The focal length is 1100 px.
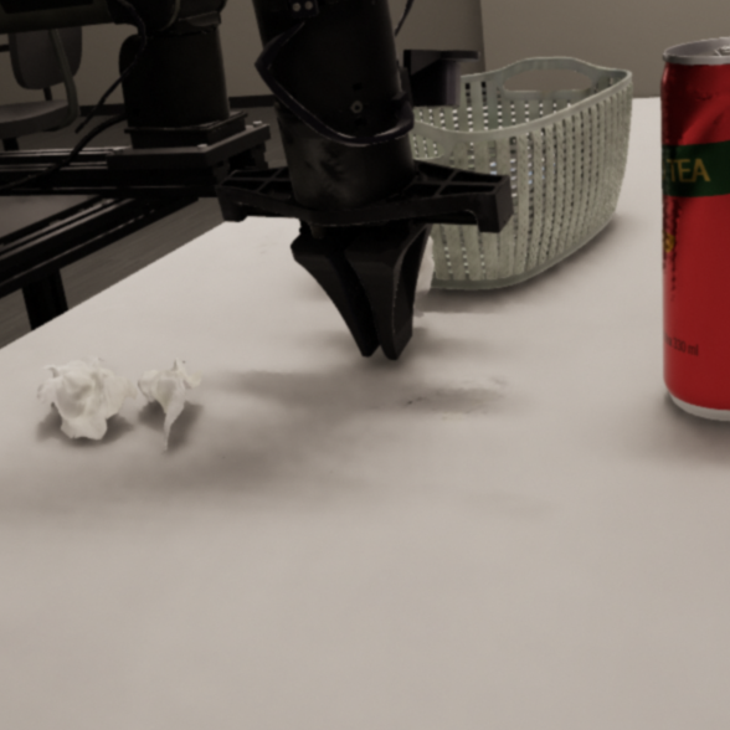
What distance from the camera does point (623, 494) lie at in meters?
0.410

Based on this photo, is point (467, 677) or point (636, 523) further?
point (636, 523)

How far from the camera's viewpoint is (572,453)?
445 millimetres

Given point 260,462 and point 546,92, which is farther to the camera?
point 546,92

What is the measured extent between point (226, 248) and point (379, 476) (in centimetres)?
39.2

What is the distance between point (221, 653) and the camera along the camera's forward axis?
0.347 m

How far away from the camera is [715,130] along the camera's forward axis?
41.0 cm

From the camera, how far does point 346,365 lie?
1.839ft

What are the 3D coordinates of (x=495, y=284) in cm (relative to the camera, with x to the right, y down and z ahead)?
(7.6, -4.7, 64.2)

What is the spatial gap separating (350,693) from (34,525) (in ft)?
0.578

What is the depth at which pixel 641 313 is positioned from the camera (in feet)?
1.909

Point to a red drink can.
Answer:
[726, 193]

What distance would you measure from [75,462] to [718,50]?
0.321 meters

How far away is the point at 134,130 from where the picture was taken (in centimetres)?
103.0

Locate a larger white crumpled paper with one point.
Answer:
(71,386)

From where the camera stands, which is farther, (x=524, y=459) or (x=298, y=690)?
(x=524, y=459)

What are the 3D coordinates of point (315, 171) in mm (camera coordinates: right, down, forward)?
(-21, -84, 481)

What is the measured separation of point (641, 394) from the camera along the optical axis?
490 mm

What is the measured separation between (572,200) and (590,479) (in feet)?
0.906
